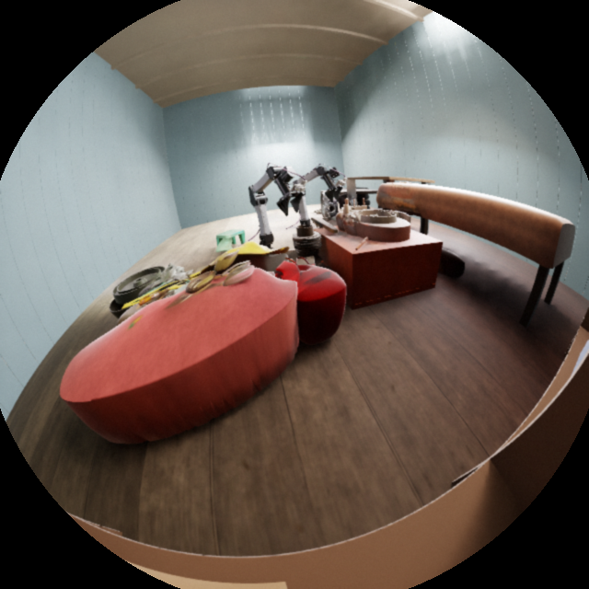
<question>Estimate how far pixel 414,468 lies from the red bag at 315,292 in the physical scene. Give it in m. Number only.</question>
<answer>0.498</answer>
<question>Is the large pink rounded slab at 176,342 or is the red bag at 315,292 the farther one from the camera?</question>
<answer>red bag</answer>
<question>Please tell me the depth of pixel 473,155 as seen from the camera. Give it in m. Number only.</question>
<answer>1.194</answer>
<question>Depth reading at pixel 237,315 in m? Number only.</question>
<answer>0.453</answer>
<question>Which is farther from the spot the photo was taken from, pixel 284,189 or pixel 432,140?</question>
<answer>pixel 432,140</answer>
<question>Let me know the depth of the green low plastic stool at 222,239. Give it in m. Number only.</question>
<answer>1.697</answer>
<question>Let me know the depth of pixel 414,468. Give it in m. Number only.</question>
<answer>0.285</answer>
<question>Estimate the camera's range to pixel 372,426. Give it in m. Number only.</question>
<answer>0.398</answer>
